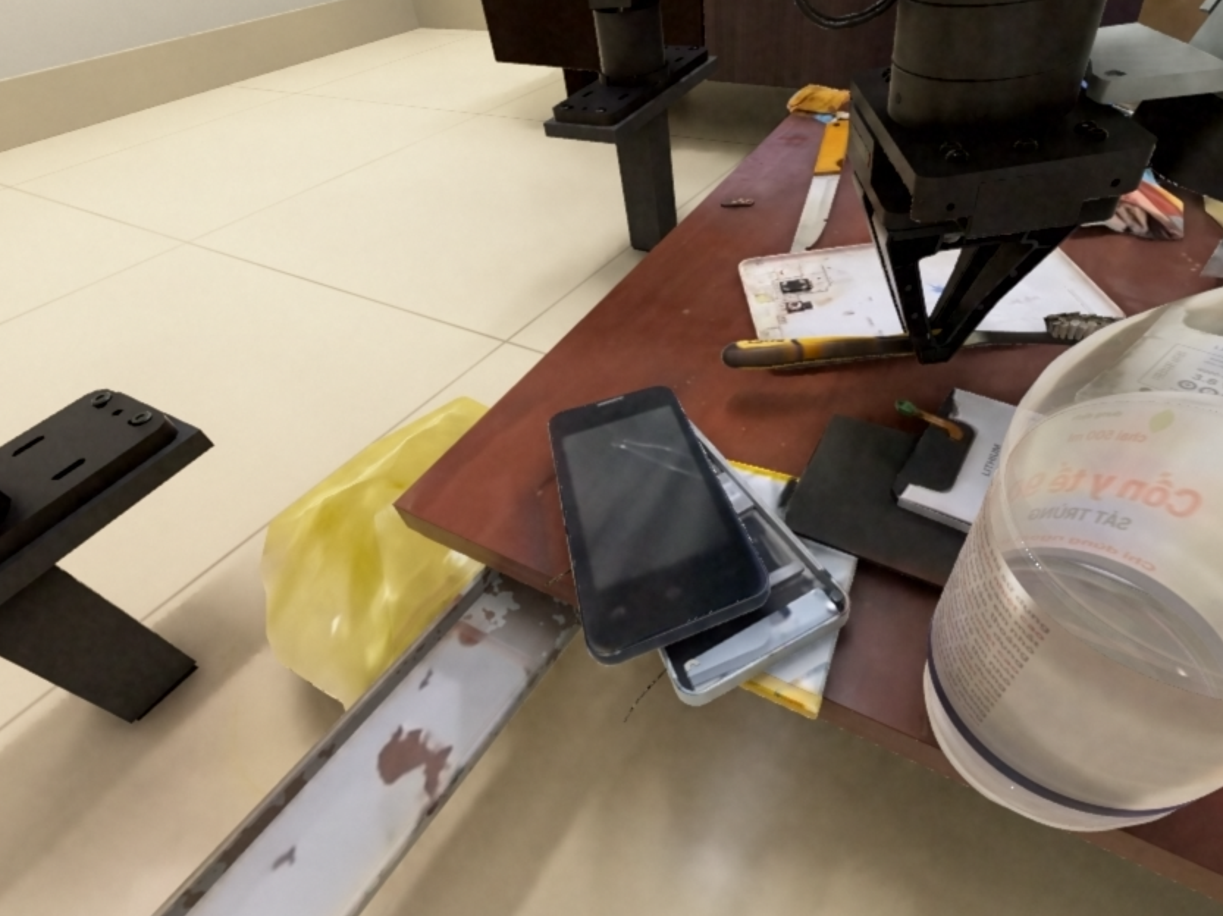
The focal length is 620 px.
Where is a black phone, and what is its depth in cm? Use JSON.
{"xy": [630, 505], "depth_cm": 23.0}
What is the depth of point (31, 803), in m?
0.332
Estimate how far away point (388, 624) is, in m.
0.313
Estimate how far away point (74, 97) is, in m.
1.343
